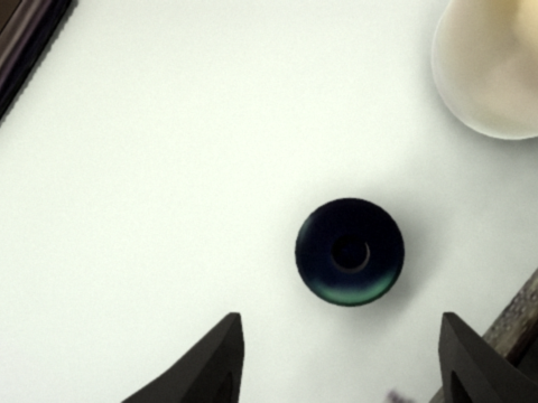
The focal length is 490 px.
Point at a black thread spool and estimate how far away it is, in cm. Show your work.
Location: (348, 250)
Endpoints: (295, 252), (404, 252)
Span in the image = 404 − 295 = 109 px
Real span ≈ 3.5 cm
Distance = focal length × real span ÷ span in the image = 490 × 3.5 ÷ 109 = 15.7 cm
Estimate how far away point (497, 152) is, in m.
0.19
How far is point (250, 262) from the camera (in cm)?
18.8
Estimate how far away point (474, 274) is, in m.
0.19
